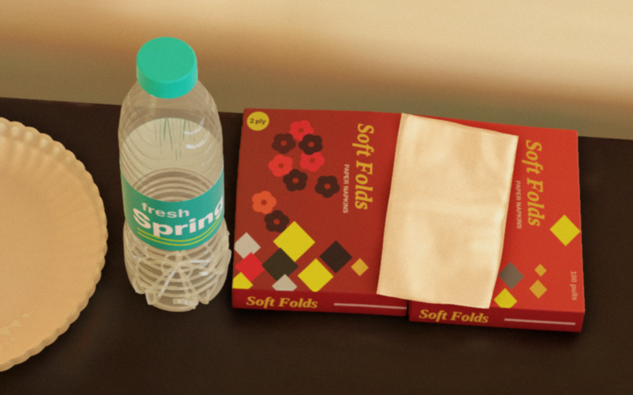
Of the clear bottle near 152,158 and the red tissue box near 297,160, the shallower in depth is the clear bottle.
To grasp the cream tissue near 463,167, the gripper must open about 72 mm.
